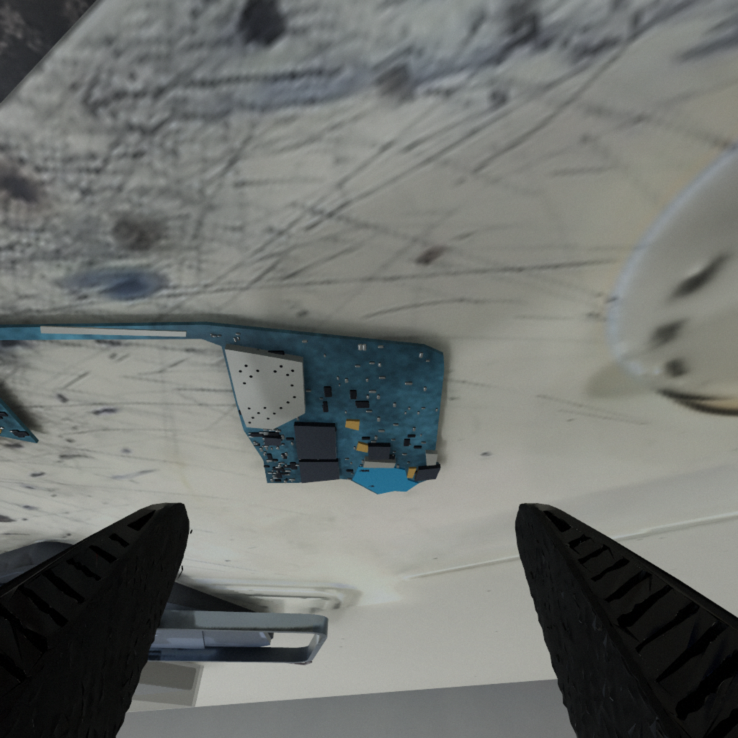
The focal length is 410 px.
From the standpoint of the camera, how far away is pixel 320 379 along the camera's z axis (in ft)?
0.291

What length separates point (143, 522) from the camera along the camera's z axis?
0.240 feet

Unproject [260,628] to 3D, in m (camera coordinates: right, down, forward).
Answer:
(-0.049, 0.117, 0.186)

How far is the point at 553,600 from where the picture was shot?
0.067m

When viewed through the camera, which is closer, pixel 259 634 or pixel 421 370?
pixel 421 370

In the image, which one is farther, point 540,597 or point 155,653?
point 155,653

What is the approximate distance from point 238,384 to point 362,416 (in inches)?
1.16

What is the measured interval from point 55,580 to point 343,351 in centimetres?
5.9

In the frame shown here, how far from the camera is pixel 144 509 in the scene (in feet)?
0.245

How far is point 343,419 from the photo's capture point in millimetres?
99

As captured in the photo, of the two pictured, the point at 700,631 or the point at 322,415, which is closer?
the point at 700,631

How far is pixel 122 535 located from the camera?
0.224ft

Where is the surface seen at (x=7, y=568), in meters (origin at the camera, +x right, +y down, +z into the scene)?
(-0.138, 0.076, 0.158)

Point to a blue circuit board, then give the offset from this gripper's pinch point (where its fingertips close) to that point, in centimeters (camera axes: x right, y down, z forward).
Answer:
[302, 416], offset (-1.3, -1.4, 1.1)

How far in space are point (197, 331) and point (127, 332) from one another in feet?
0.042

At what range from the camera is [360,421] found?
100 mm

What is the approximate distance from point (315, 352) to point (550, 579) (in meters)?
0.057

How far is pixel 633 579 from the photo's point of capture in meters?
0.061
